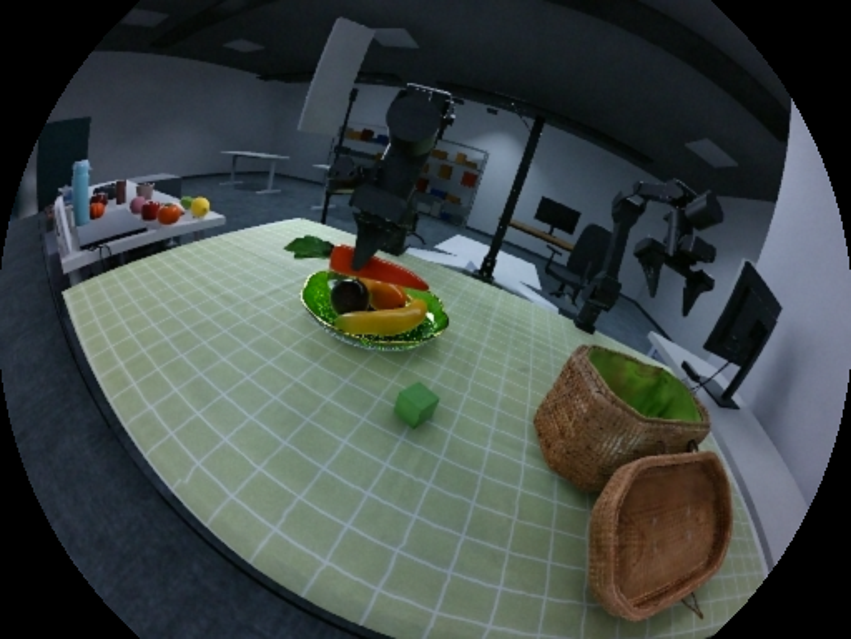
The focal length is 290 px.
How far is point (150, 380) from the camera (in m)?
0.23
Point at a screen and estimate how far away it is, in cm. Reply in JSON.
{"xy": [740, 312], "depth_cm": 53.7}
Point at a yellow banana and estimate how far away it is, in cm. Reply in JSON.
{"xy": [401, 325], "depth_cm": 44.9}
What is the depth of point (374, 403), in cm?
33.3
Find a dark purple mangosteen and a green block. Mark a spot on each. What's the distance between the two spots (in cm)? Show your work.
Dark purple mangosteen: pixel (343, 302), depth ≈ 42.6 cm
Green block: pixel (413, 406), depth ≈ 30.6 cm
Offset in the image plane ≈ 16.1 cm
Depth offset = 42.6 - 30.6 = 12.0 cm
Distance = √(offset in the image plane² + depth offset²) = √(16.1² + 12.0²) = 20.1 cm
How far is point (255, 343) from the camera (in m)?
0.35
